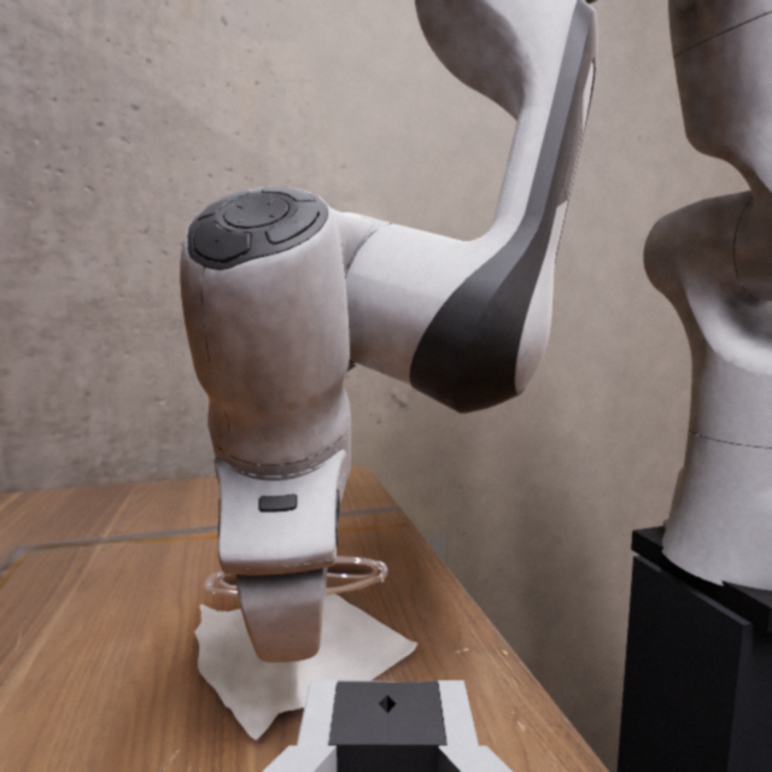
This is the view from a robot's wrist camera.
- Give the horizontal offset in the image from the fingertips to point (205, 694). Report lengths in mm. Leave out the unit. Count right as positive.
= -136
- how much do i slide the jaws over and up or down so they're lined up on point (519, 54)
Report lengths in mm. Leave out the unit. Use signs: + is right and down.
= +78, -228
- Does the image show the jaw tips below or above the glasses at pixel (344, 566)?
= below
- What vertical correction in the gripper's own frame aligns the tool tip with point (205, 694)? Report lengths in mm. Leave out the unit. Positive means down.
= +207
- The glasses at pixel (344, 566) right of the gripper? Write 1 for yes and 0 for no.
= 0
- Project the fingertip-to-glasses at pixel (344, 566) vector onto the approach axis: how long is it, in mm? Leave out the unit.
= 327
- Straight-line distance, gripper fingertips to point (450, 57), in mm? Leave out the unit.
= 389
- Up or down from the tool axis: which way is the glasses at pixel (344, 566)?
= down
